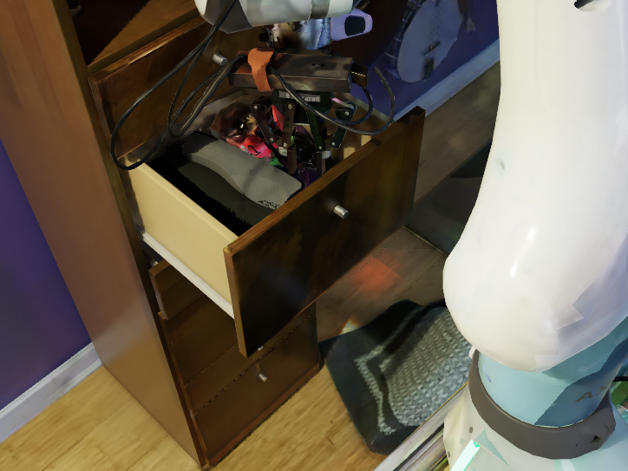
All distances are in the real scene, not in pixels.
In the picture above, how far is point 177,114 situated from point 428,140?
64.07 inches

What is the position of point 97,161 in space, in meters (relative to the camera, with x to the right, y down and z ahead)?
(-0.283, -0.096, 0.976)

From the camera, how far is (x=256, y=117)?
964mm

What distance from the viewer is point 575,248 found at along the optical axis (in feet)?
1.410

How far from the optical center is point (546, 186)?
430 millimetres

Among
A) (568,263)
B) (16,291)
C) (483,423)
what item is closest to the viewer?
(568,263)

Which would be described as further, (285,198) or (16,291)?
(16,291)

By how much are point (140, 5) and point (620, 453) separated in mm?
741

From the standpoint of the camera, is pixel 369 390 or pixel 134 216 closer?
pixel 134 216

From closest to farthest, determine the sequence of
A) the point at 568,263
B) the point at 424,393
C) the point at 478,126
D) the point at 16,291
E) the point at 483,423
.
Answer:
the point at 568,263
the point at 483,423
the point at 16,291
the point at 424,393
the point at 478,126

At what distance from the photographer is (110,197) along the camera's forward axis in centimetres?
102.4

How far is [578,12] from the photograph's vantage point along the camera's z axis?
1.237 ft

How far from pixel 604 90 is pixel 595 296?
12.1cm

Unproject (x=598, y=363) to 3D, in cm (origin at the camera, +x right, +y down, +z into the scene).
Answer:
(21.5, 9.7, 56.6)

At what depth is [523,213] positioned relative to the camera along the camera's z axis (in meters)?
0.439

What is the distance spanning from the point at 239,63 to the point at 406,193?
1.205 ft

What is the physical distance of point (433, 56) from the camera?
2079mm

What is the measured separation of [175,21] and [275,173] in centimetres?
26.7

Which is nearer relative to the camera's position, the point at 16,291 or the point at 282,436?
the point at 16,291

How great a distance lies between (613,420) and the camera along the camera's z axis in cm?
64.0

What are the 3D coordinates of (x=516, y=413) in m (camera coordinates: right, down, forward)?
(0.171, 0.150, 0.630)

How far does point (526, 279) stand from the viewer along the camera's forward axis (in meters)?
0.433

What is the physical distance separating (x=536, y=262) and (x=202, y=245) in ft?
1.975
